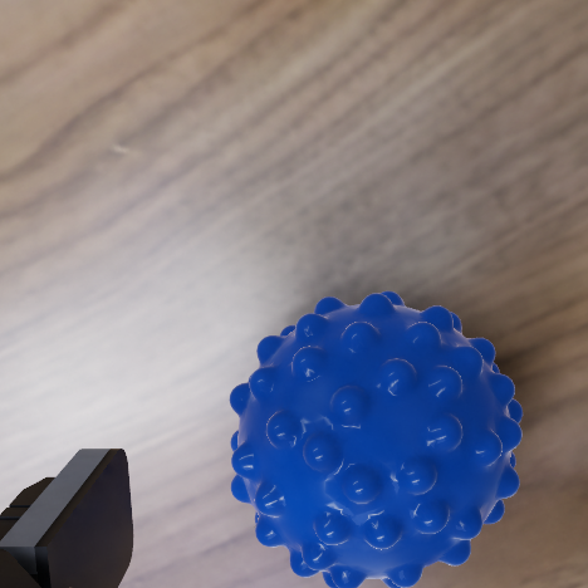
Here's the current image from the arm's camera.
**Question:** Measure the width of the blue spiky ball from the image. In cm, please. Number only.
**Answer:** 5.8

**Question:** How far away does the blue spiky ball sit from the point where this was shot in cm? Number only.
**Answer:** 14.8

